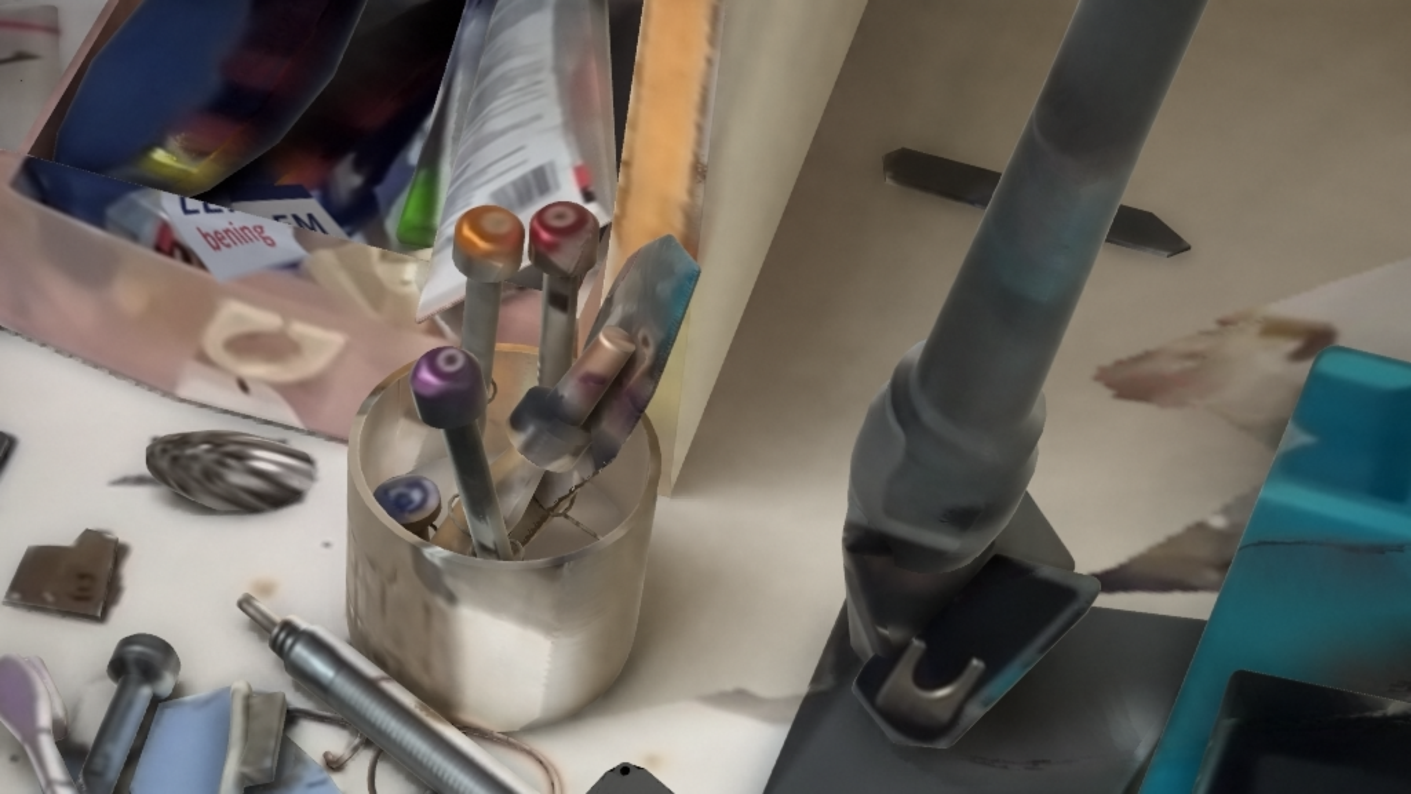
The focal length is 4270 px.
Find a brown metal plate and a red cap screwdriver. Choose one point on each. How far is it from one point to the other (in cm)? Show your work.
Brown metal plate: at (42, 583), depth ~ 120.9 cm
Red cap screwdriver: at (564, 240), depth ~ 113.9 cm
Gap across the image ~ 17.8 cm
Depth gap = 120.9 - 113.9 = 7.0 cm
Distance = sqrt(gap across the image**2 + depth gap**2) = sqrt(17.8**2 + 7.0**2) = 19.1 cm
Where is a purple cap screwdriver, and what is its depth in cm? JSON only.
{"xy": [454, 390], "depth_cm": 109.2}
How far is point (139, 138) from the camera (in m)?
1.250
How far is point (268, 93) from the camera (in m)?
1.257
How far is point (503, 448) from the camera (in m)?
1.222
